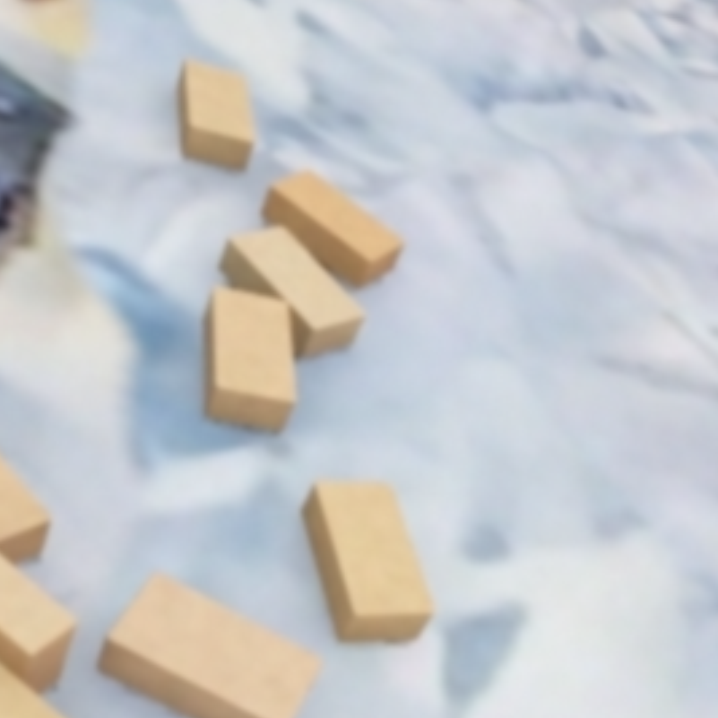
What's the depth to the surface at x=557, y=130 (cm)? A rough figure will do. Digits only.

25

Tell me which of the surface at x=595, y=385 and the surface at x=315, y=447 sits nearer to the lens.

surface at x=315, y=447

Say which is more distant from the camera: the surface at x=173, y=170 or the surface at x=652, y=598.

surface at x=173, y=170

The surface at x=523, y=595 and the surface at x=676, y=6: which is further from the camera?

surface at x=676, y=6

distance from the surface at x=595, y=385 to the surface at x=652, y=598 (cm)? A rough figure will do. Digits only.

4

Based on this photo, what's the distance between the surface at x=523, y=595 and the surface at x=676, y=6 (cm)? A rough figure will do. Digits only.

25

